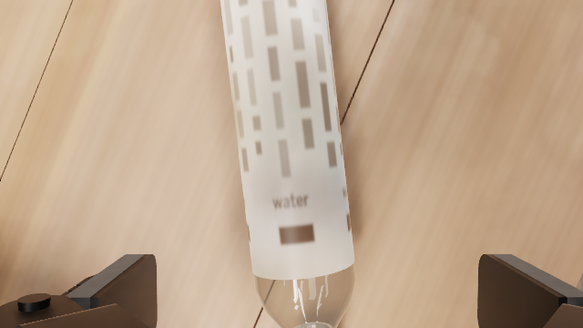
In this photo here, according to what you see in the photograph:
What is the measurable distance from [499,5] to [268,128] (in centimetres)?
14.4

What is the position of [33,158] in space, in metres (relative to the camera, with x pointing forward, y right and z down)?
(0.248, -0.136, -0.003)

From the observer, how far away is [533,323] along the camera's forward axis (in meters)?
0.097

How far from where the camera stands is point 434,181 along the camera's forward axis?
9.84 inches

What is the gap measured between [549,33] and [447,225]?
11.4cm

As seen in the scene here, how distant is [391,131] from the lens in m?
0.249

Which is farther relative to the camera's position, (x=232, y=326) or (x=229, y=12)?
(x=232, y=326)

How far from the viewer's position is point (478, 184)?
25.0 centimetres

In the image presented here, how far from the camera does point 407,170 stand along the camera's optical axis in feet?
0.819

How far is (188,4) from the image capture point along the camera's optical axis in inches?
9.68

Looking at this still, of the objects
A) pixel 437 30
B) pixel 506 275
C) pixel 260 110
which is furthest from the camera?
pixel 437 30

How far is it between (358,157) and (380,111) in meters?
0.027

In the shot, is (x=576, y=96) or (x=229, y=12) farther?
(x=576, y=96)

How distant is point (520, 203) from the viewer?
0.251 meters

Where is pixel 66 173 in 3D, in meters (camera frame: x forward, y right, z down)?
(0.249, -0.119, 0.005)

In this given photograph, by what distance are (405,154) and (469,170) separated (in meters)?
0.035

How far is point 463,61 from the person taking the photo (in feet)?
0.812
